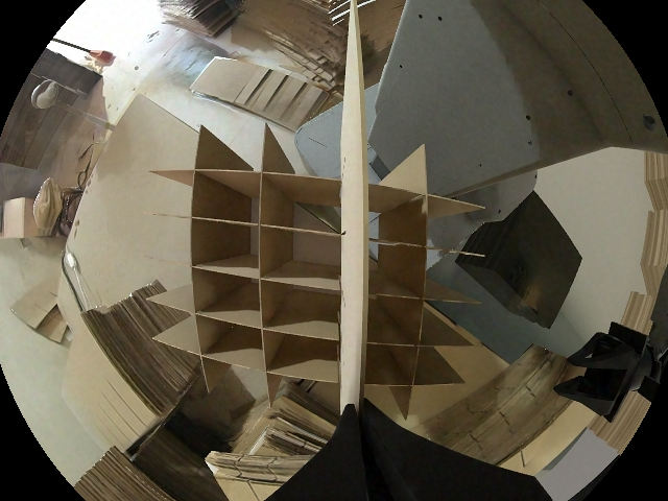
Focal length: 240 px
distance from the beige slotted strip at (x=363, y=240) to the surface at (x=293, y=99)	36.4 in
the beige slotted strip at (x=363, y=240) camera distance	2.6 in
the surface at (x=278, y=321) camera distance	10.1 in
